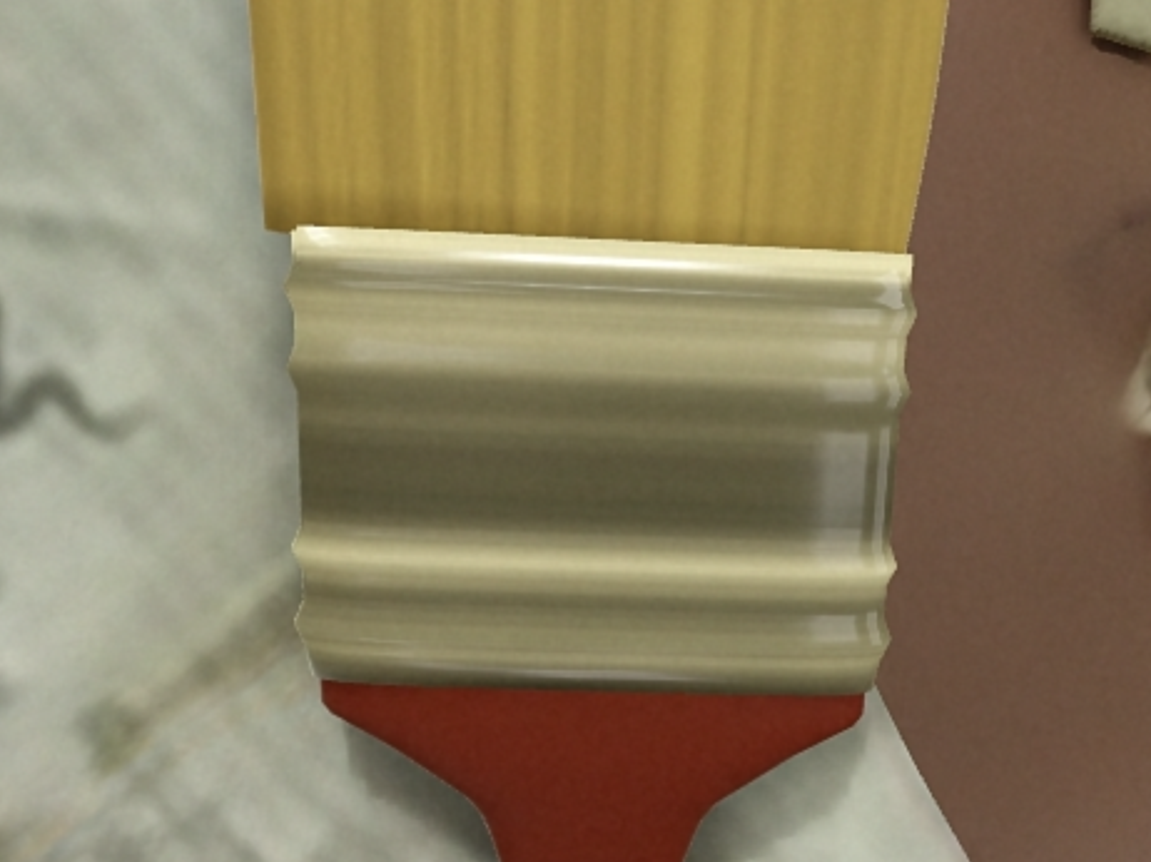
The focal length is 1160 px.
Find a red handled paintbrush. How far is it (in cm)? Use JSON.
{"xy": [611, 95], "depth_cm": 9.5}
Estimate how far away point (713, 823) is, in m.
0.125
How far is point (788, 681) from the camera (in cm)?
10.7
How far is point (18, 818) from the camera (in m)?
0.121
